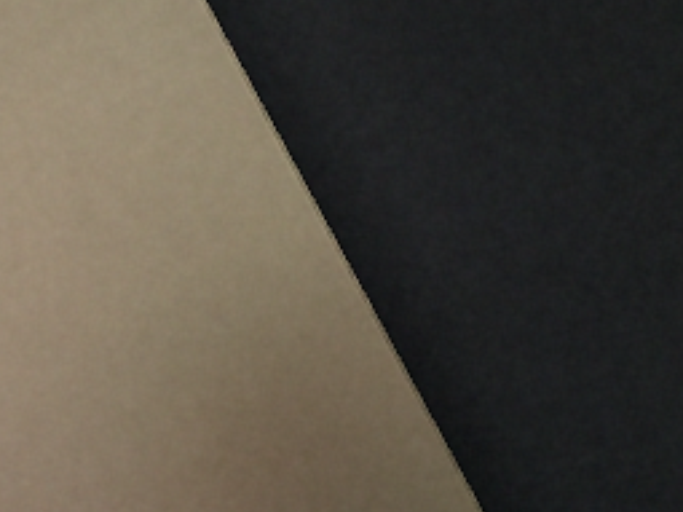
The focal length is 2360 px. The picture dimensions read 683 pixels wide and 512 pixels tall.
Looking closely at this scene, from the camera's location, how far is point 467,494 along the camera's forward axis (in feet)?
0.423

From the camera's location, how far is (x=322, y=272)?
0.422 ft

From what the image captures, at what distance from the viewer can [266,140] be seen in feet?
0.422

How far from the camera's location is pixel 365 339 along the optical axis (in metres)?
0.129

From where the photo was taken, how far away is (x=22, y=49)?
0.414 ft

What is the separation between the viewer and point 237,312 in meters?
0.127

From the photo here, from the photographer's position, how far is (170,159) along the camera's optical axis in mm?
127

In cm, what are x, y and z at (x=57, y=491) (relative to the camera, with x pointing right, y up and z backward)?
(-1.5, -1.2, -12.4)

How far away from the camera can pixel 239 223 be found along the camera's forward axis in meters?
0.128

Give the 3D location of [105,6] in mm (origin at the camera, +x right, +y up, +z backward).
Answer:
(-13, 14, -127)

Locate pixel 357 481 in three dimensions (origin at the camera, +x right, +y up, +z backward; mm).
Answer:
(1, -12, -128)

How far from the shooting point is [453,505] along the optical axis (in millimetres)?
129
